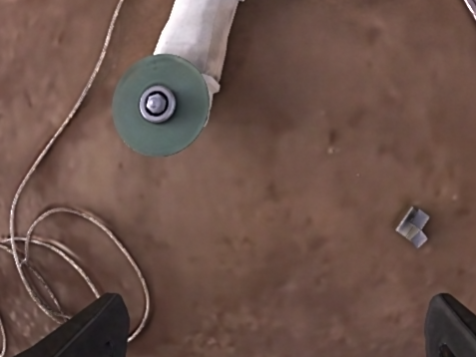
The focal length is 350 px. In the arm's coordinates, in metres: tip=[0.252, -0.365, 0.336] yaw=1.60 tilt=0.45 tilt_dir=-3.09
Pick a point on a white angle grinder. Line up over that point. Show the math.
White angle grinder: at (181, 106)
Going straight down, the gripper lands at: (278, 193)
Offset right in the image: about -0.084 m
Offset up in the image: about 0.083 m
Image right, in the arm's axes = (cos(yaw), sin(yaw)) = (cos(1.60), sin(1.60)) = (-0.029, 1.000)
Image up, in the arm's axes = (-sin(yaw), cos(yaw)) = (-1.000, -0.029)
Move = offset right * image right + offset up * image up = -0.084 * (-0.029, 1.000) + 0.083 * (-1.000, -0.029) = (-0.081, -0.086) m
New position = tip + move = (0.252, -0.365) + (-0.081, -0.086) = (0.171, -0.451) m
Distance to move = sqrt((-0.081)^2 + (-0.086)^2) = 0.118 m
Already lined up (within 0.02 m)? 0.118 >= 0.02, so no
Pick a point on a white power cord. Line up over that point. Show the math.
White power cord: at (129, 339)
Going straight down, the gripper lands at: (278, 193)
Offset right in the image: about -0.188 m
Offset up in the image: about -0.196 m
Image right, in the arm's axes = (cos(yaw), sin(yaw)) = (cos(1.60), sin(1.60)) = (-0.029, 1.000)
Image up, in the arm's axes = (-sin(yaw), cos(yaw)) = (-1.000, -0.029)
Move = offset right * image right + offset up * image up = -0.188 * (-0.029, 1.000) + (-0.196) * (-1.000, -0.029) = (0.201, -0.182) m
New position = tip + move = (0.252, -0.365) + (0.201, -0.182) = (0.453, -0.547) m
Distance to move = sqrt(0.201^2 + (-0.182)^2) = 0.271 m
Already lined up (within 0.02 m)? 0.271 >= 0.02, so no
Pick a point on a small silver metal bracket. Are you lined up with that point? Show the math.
Small silver metal bracket: at (413, 222)
Going straight down, the gripper lands at: (278, 193)
Offset right in the image: about 0.149 m
Offset up in the image: about -0.030 m
Image right, in the arm's axes = (cos(yaw), sin(yaw)) = (cos(1.60), sin(1.60)) = (-0.029, 1.000)
Image up, in the arm's axes = (-sin(yaw), cos(yaw)) = (-1.000, -0.029)
Move = offset right * image right + offset up * image up = 0.149 * (-0.029, 1.000) + (-0.030) * (-1.000, -0.029) = (0.026, 0.150) m
New position = tip + move = (0.252, -0.365) + (0.026, 0.150) = (0.278, -0.215) m
Distance to move = sqrt(0.026^2 + 0.150^2) = 0.152 m
Lined up (within 0.02 m)? 0.152 >= 0.02, so no
